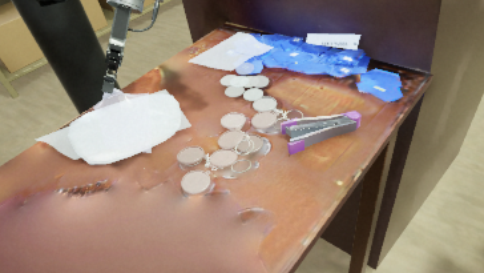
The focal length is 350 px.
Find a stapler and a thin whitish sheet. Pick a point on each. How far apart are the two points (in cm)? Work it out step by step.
Stapler: pixel (341, 124), depth ≈ 51.6 cm
Thin whitish sheet: pixel (125, 127), depth ≈ 58.3 cm
Offset across the image ≈ 34.4 cm
Depth offset = 58.3 - 51.6 = 6.7 cm
Distance = sqrt(offset across the image^2 + depth offset^2) = sqrt(34.4^2 + 6.7^2) = 35.0 cm
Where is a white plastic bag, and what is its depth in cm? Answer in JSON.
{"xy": [69, 137], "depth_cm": 59.3}
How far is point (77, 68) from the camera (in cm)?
82.6
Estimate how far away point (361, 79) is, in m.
0.62
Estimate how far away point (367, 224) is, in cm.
88.5
